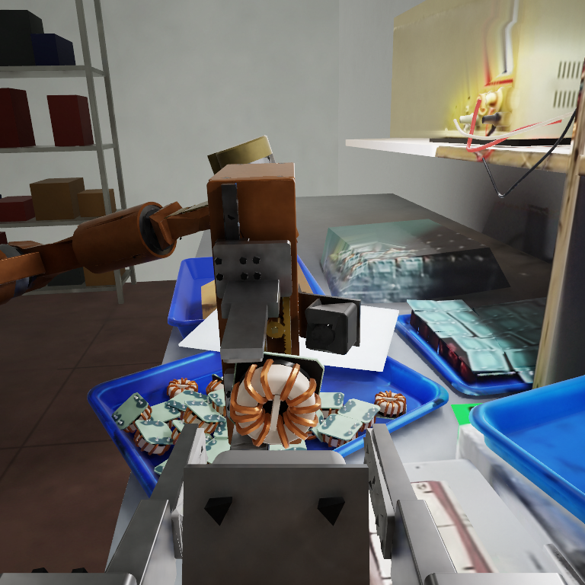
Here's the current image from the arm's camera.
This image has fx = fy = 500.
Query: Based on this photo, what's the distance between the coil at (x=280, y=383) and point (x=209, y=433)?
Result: Approximately 334 mm.
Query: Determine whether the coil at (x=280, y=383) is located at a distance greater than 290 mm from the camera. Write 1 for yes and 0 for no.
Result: 0
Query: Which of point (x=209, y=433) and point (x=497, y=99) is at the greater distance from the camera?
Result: Point (x=497, y=99).
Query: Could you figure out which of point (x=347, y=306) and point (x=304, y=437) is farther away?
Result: Point (x=347, y=306).
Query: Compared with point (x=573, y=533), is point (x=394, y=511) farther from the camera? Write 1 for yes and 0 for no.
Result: 0
